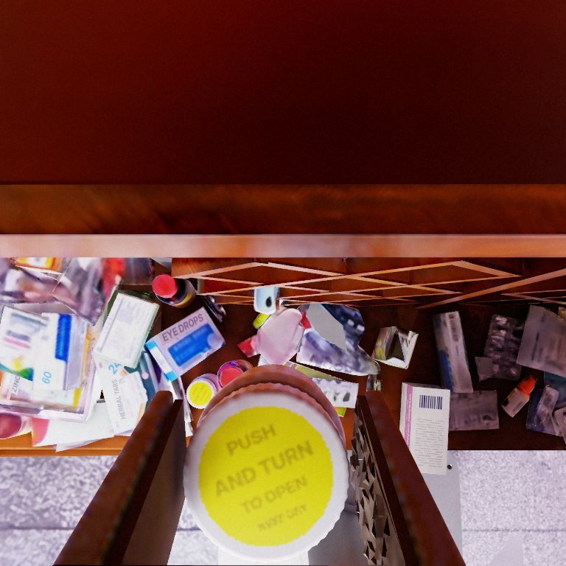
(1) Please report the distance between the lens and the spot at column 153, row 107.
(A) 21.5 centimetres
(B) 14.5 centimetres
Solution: B
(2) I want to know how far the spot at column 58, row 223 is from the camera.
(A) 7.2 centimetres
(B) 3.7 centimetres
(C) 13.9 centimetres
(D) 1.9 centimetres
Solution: C
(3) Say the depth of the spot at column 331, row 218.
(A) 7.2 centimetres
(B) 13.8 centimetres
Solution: B
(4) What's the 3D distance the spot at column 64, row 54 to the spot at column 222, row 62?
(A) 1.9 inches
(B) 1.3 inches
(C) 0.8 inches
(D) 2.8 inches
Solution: A
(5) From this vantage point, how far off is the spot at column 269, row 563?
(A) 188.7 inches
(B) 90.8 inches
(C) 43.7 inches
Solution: C
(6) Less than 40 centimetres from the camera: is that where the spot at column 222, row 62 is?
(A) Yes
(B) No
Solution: A
